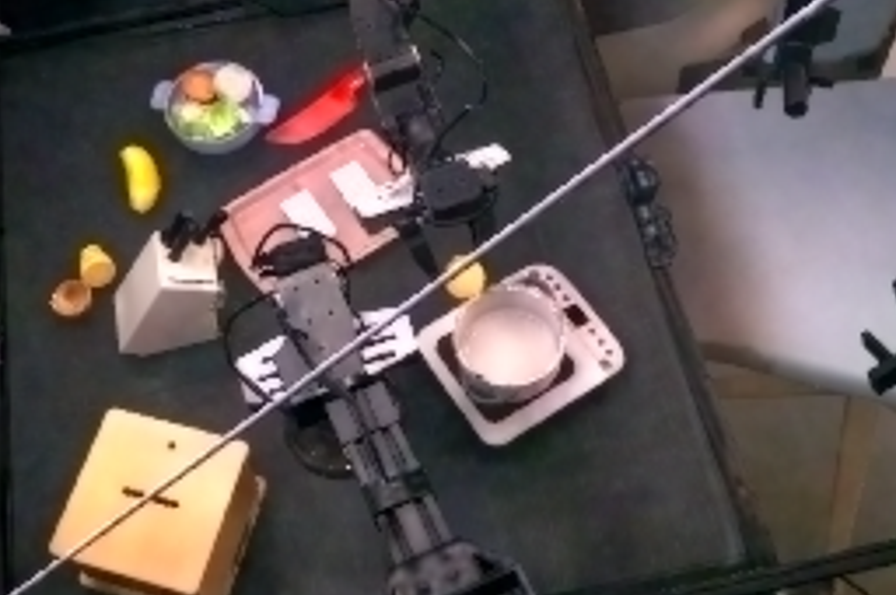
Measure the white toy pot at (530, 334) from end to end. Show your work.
Physical span ≈ 12.3 cm
Opposite edges: (496, 283), (525, 398)
Span in the image = √((525 − 496)² + (398 − 283)²) = 119 px
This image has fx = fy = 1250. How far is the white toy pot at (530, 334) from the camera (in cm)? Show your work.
Depth = focal length × physical span / span in the image = 1250 × 12.3 / 119 = 129.2 cm
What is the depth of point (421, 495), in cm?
81.4
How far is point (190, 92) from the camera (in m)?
1.49
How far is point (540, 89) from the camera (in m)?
1.52
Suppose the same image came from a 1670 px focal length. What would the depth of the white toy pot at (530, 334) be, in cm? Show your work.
Depth = focal length × physical span / span in the image = 1670 × 12.3 / 119 = 172.6 cm
